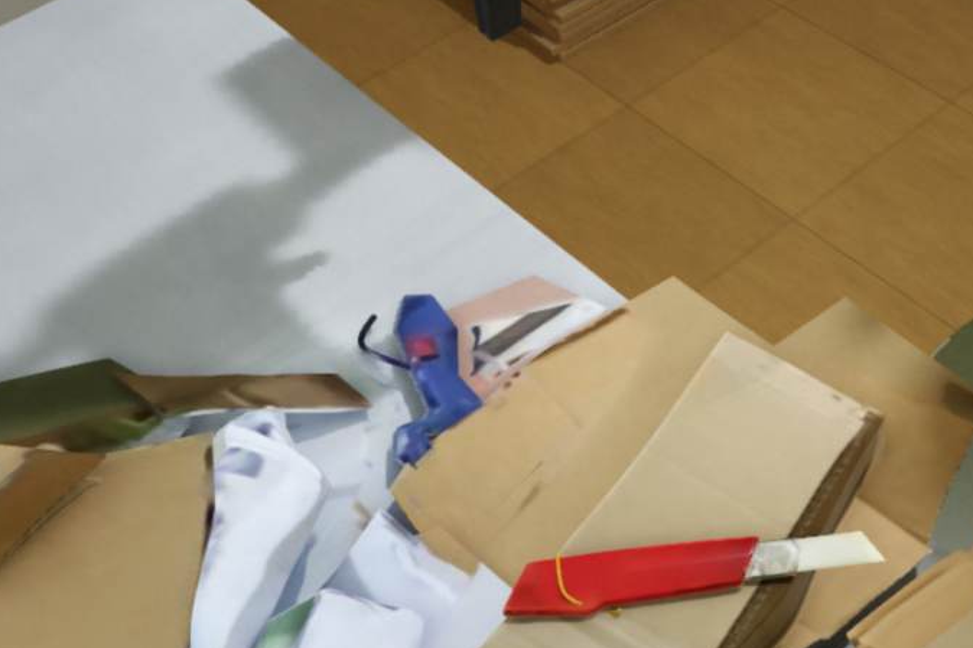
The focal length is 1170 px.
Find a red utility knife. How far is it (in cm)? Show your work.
Pixel: (559, 590)
Opposite edges: (512, 591), (880, 554)
Apparent size = sqrt((880 - 512)^2 + (591 - 554)^2) = 370 px
True size: about 18.6 cm
Depth = focal length * true size / apparent size = 1170 * 18.6 / 370 = 58.8 cm
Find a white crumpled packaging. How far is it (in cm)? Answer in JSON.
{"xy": [285, 492], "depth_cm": 60.8}
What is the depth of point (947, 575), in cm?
62.8
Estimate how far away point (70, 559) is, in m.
0.570
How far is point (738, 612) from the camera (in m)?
0.582
